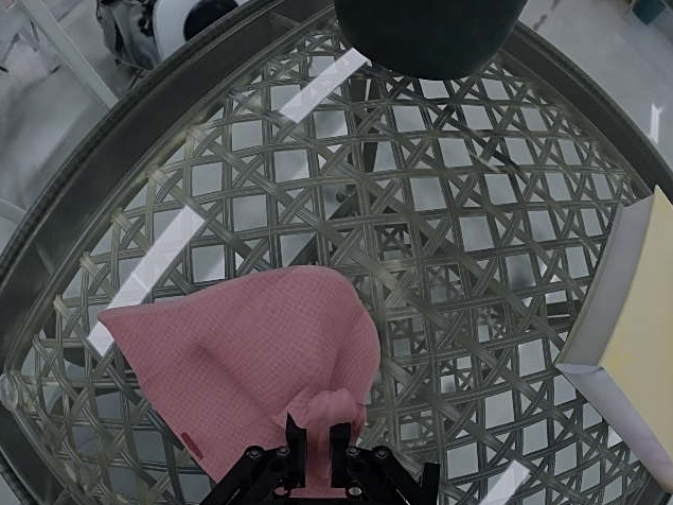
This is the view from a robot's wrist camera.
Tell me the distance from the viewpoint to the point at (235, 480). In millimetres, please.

approximately 86 millimeters

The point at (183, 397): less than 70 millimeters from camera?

no

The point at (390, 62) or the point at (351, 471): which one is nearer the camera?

the point at (351, 471)

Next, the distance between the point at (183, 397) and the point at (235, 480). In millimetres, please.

approximately 61 millimeters

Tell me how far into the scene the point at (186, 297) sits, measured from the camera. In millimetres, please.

approximately 140 millimeters

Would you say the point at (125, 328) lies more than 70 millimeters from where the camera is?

yes

